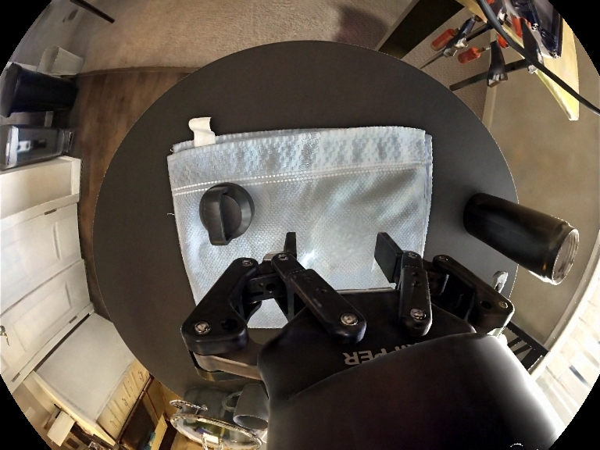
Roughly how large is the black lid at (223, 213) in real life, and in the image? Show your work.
Actual span ≈ 7.7 cm
Endpoints: (201, 223), (253, 200)
Span in the image = √((253 − 201)² + (223 − 200)²) = 57 px
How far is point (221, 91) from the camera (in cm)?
29.2
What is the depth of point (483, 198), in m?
0.302
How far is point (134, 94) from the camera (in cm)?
92.6
